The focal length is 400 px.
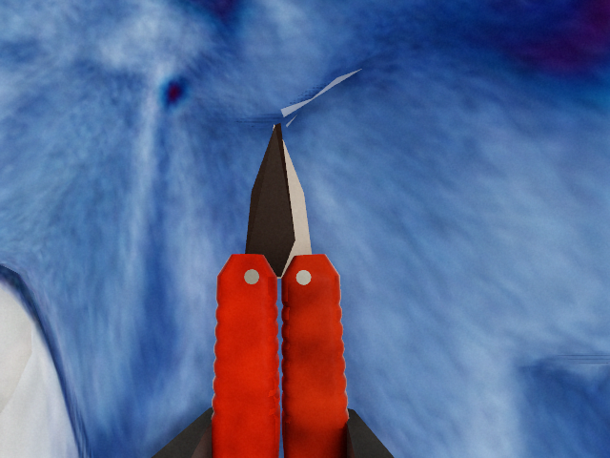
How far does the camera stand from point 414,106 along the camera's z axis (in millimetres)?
77

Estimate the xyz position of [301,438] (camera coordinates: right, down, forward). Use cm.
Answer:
(-0.1, 3.5, 6.6)

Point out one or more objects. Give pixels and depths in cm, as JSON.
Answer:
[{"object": "red thread scissors", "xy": [271, 212], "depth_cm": 7.6}]

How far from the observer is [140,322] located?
0.273 feet

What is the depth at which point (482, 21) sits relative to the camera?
0.214 feet

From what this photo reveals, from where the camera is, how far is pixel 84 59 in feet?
0.372

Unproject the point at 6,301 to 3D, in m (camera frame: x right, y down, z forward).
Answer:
(-0.091, 0.022, 0.123)

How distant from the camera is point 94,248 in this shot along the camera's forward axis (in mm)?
102

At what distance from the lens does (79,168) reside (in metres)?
0.114

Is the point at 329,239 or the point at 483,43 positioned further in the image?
the point at 329,239

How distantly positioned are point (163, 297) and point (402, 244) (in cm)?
5.2

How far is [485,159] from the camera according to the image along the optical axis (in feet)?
0.217

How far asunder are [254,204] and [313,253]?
1.9 centimetres

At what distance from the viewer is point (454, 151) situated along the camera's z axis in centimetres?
7.1

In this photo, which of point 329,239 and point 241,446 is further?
point 329,239

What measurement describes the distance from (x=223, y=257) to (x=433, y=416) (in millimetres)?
57

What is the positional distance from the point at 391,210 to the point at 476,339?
0.029 meters

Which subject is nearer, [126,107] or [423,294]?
[423,294]
